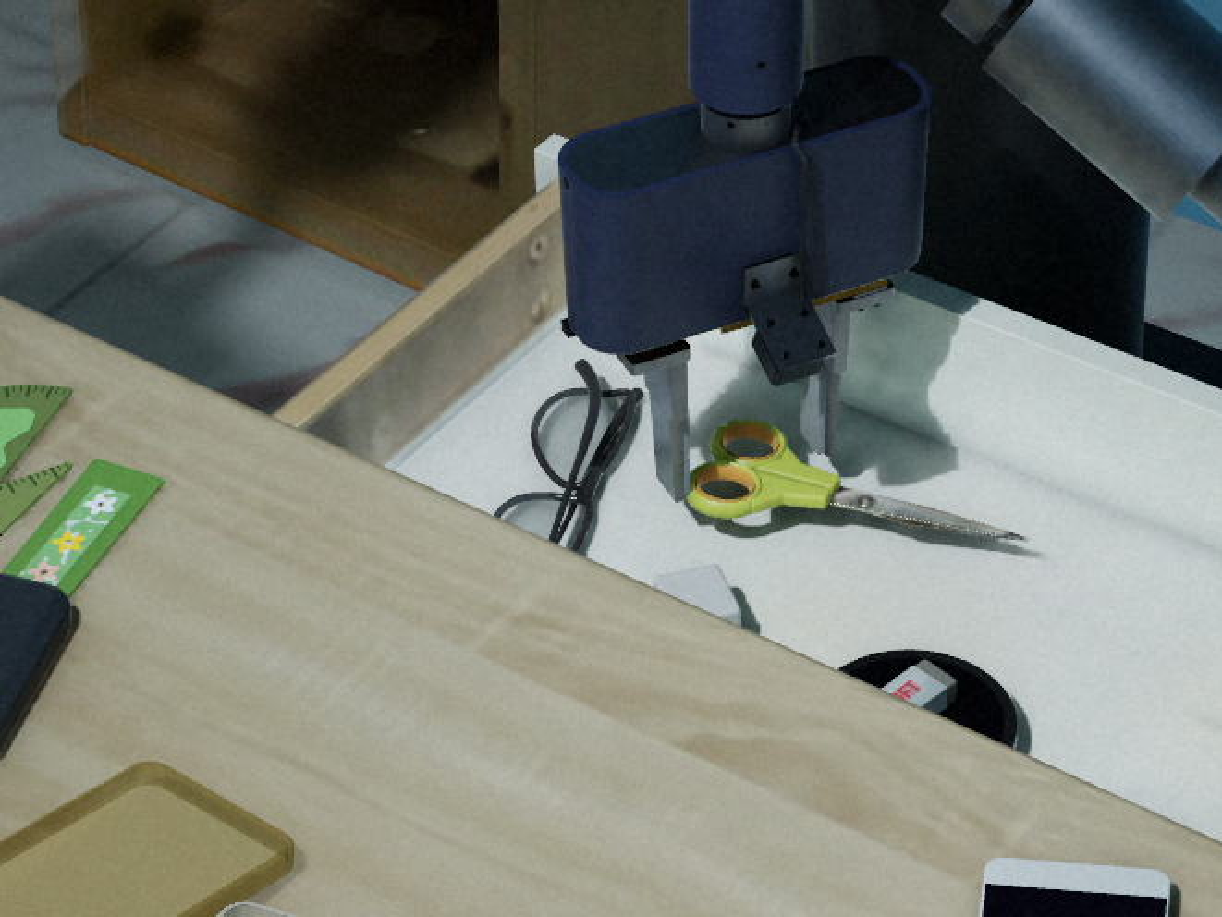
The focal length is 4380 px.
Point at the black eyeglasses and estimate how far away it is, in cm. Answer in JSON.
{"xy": [579, 433], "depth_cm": 195.8}
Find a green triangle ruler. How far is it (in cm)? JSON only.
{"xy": [37, 487], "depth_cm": 179.4}
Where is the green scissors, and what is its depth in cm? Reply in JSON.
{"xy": [779, 483], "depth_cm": 189.6}
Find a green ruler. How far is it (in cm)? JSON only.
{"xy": [78, 516], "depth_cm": 177.9}
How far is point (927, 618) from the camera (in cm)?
186.7
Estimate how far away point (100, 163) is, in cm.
326.5
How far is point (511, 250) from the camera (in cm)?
196.5
